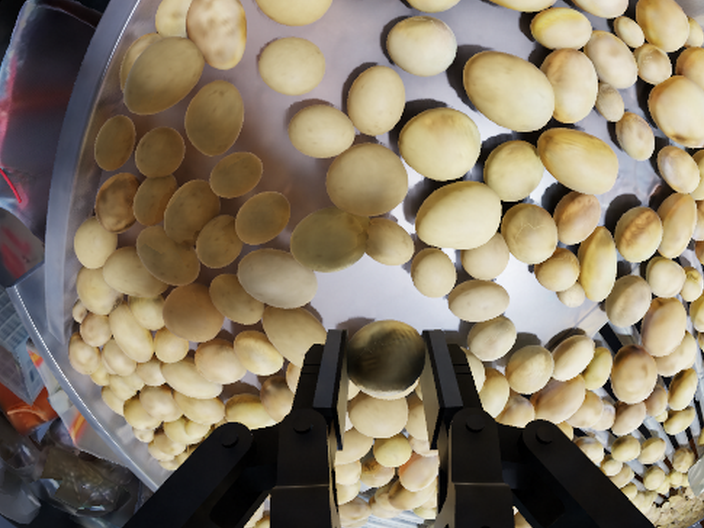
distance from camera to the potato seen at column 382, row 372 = 0.10 m.
